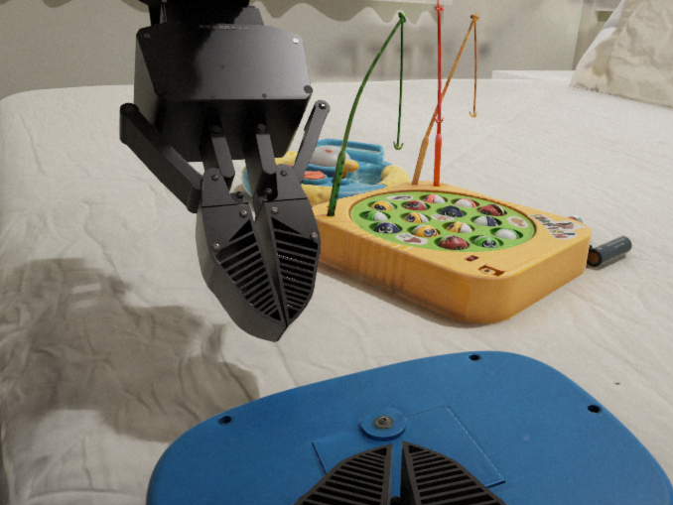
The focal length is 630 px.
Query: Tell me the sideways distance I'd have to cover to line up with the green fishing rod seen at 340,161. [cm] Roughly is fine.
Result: 3 cm left
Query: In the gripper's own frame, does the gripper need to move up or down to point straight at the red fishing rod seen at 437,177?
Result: up
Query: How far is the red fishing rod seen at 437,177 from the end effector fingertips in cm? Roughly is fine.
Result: around 38 cm
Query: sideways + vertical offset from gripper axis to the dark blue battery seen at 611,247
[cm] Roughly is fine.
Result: 17 cm right; 3 cm up
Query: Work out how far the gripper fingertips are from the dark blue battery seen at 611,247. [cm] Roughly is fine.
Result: around 35 cm
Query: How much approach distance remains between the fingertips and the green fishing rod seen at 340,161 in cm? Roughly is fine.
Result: around 27 cm
